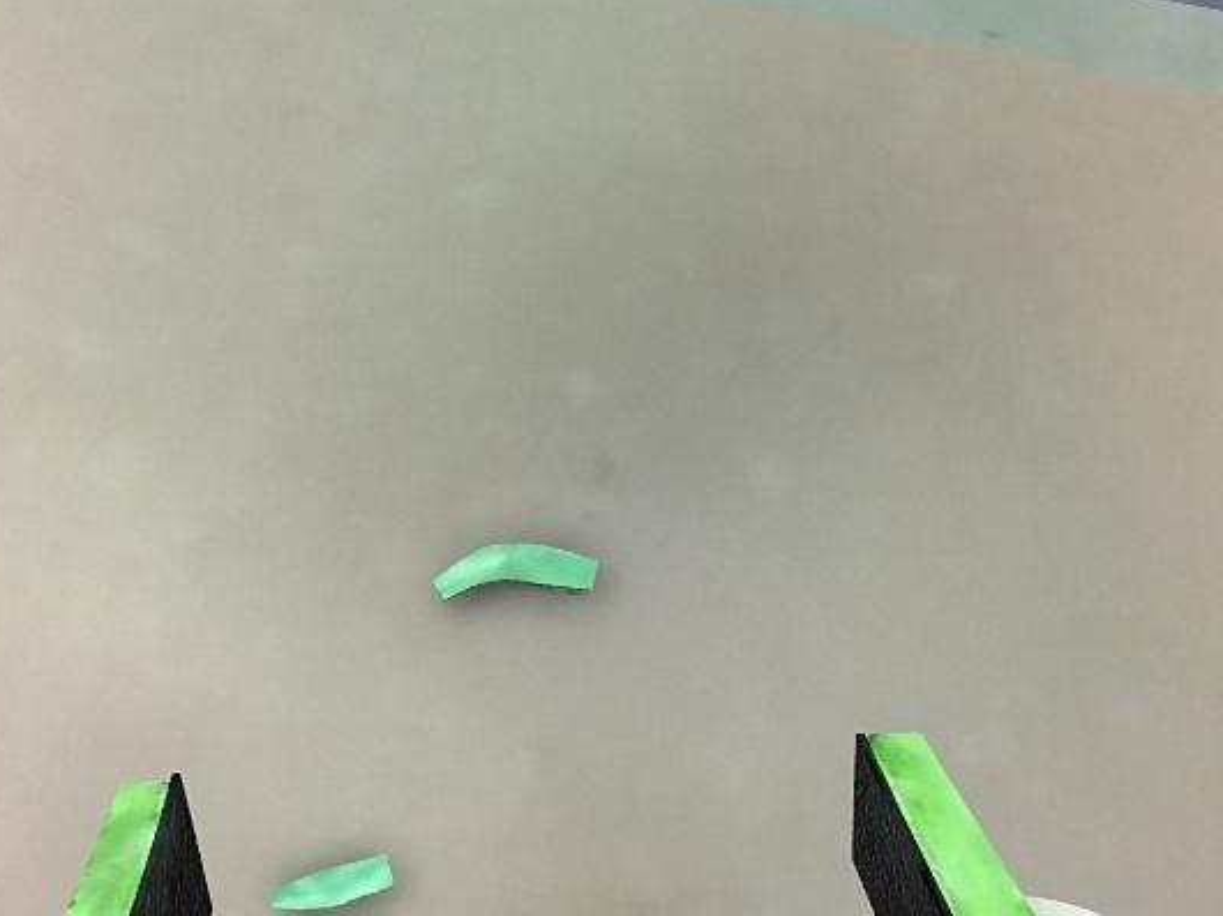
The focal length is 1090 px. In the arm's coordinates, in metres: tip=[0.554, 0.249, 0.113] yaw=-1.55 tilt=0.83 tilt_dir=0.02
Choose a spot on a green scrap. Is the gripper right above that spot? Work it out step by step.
Green scrap: at (485, 561)
Spot straight below the gripper: (530, 831)
Error right in the image ≈ -0.007 m
Error up in the image ≈ 0.057 m
Image right, in the arm's axes = (cos(yaw), sin(yaw)) = (cos(-1.55), sin(-1.55)) = (0.021, -1.000)
Image up, in the arm's axes = (-sin(yaw), cos(yaw)) = (1.000, 0.021)
Move = error right × image right + error up × image up = -0.007 × (0.021, -1.000) + 0.057 × (1.000, 0.021) = (0.057, 0.008) m
Target = tip + move = (0.554, 0.249) + (0.057, 0.008) = (0.611, 0.257) m
Distance to move = √(0.057² + 0.008²) = 0.058 m
Lined up (within 0.02 m)? 0.058 ≥ 0.02, so no
